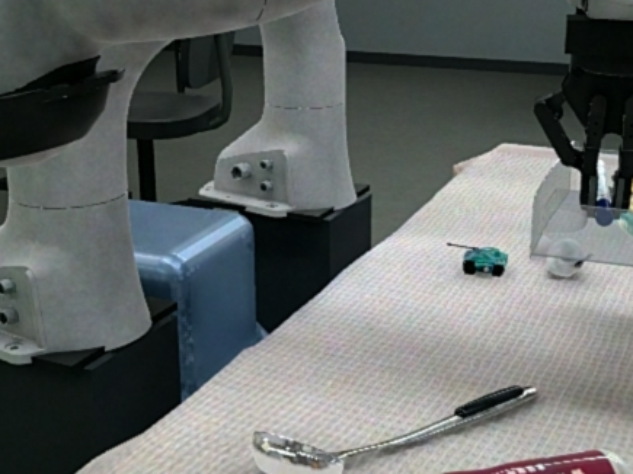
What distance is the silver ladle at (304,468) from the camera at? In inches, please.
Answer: Looks like 29 inches.
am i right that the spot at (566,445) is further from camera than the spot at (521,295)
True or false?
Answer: false
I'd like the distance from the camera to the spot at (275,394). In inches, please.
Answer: It's about 36 inches away.
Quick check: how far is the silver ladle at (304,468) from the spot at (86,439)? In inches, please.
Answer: The distance is about 13 inches.
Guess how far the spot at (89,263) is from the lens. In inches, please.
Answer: Looks like 39 inches.
